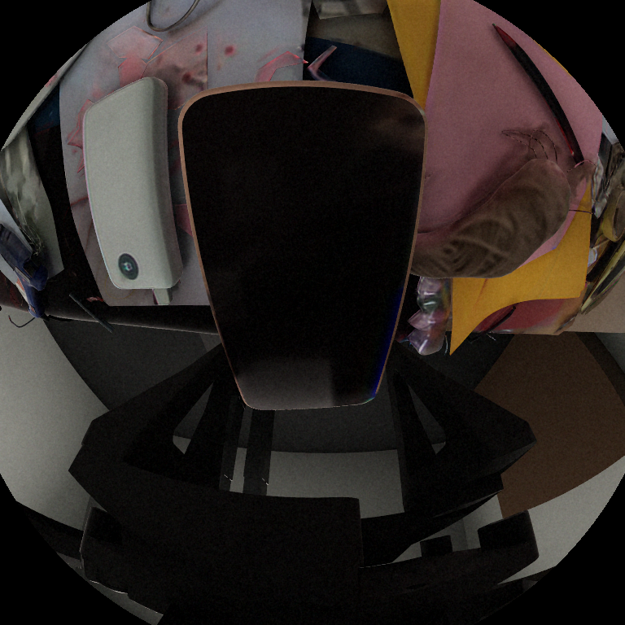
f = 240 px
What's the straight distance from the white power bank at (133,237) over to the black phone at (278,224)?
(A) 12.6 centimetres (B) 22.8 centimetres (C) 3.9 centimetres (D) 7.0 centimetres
(A)
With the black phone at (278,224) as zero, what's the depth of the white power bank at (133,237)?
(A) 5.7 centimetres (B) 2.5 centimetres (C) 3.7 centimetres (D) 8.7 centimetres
(A)
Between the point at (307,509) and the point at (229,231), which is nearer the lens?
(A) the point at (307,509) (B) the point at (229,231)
(A)
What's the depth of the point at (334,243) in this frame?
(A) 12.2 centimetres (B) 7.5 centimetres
(B)
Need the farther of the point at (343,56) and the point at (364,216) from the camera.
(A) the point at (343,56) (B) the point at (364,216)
(A)
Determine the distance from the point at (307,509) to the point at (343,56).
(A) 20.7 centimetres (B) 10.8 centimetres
(A)
